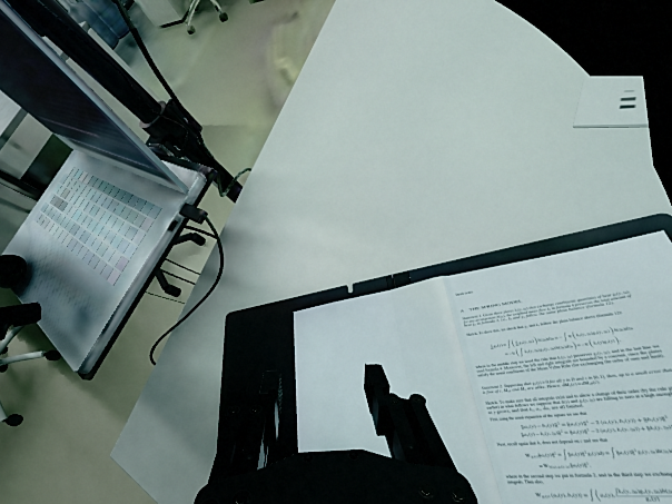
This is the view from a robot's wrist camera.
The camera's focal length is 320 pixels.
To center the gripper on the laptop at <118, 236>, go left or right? Left
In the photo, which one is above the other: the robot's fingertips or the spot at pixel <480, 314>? The spot at pixel <480, 314>
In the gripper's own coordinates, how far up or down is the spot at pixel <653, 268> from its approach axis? Up 1.7 cm
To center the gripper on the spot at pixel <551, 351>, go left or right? Right
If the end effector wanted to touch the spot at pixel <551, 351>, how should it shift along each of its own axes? Right 20.7 cm / down 5.3 cm / forward 8.8 cm
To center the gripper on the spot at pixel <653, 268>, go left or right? Right
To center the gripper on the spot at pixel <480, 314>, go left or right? Right
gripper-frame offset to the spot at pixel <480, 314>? Right 16.3 cm / down 4.0 cm / forward 13.1 cm
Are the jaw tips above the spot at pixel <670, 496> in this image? Yes
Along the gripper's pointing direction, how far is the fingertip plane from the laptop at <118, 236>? 26.9 cm
